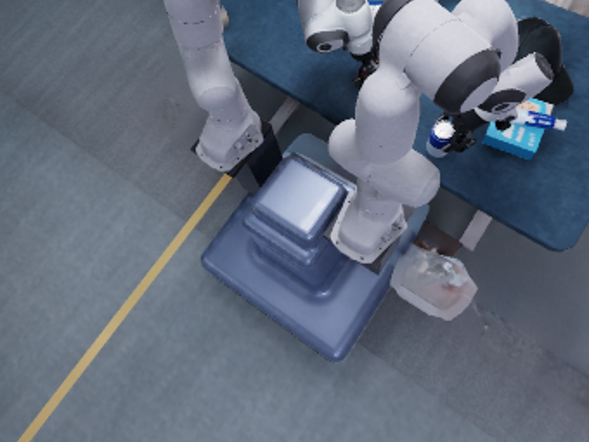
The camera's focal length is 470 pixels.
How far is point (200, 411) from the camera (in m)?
1.918
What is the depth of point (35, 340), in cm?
210.9
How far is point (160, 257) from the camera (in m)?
2.173
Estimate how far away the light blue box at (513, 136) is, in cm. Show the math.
Actual size ≈ 14.2 cm
Edge pixels: (487, 126), (538, 145)
Apparent size = sqrt((538 - 487)^2 + (145 - 126)^2) = 54 px
Depth = focal length * actual size / apparent size = 470 * 14.2 / 54 = 123.6 cm
